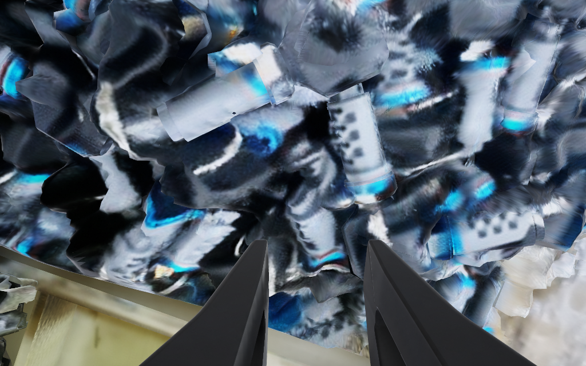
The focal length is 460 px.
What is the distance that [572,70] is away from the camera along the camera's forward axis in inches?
5.74

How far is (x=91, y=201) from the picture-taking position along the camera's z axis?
15.4cm

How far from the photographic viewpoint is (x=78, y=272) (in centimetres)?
16.2

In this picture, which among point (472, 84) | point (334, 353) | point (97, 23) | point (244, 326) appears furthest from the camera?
point (334, 353)

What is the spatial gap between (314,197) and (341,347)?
0.078m

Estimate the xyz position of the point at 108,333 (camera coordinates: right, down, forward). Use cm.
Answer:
(-8.0, 6.5, 19.8)

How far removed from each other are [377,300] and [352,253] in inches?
2.06

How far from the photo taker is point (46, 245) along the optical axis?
0.517ft

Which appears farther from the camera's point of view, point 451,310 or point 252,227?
point 252,227

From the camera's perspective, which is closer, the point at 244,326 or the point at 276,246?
the point at 244,326

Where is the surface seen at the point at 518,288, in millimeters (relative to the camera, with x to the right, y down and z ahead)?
(95, 44, 192)

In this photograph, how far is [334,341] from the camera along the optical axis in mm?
186

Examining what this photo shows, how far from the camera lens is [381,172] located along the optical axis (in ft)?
0.436

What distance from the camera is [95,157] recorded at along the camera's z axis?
0.142 metres

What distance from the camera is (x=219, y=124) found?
0.118 metres

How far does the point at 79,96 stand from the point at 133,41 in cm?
2.8

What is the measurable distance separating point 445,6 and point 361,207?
6.1 centimetres

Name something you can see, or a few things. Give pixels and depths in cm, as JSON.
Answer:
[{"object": "light grey cylinder", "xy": [344, 108], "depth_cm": 12.9}]
